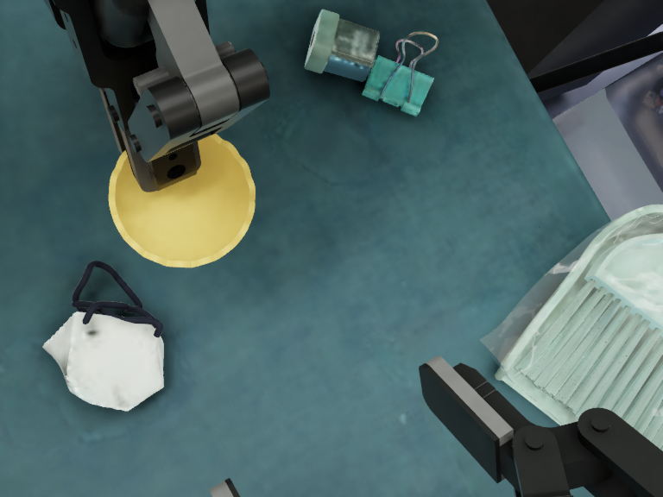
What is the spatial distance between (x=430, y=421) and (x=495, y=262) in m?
0.09

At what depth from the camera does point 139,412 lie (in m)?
0.36

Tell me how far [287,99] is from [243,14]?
0.167ft

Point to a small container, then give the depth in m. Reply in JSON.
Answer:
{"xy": [359, 59], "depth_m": 0.395}

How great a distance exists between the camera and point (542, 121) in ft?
1.42

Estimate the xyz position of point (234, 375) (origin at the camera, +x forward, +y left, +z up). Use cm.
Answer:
(36.9, 4.5, -5.9)

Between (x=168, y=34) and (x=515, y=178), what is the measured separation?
28.9 centimetres

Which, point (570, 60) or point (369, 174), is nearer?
point (369, 174)

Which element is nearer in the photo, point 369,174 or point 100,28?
point 100,28

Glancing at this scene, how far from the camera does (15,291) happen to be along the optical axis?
357mm

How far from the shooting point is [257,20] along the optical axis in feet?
1.34

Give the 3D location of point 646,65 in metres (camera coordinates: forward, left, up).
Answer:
(0.617, -0.246, 0.143)

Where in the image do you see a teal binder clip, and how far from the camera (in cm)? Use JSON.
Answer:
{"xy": [389, 77], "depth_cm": 40.5}

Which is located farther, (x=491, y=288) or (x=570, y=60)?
(x=570, y=60)

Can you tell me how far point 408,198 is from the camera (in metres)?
0.41

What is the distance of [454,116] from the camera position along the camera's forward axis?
16.60 inches

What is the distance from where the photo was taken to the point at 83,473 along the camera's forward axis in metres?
0.35

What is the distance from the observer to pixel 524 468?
21.2cm

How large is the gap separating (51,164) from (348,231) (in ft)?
0.48
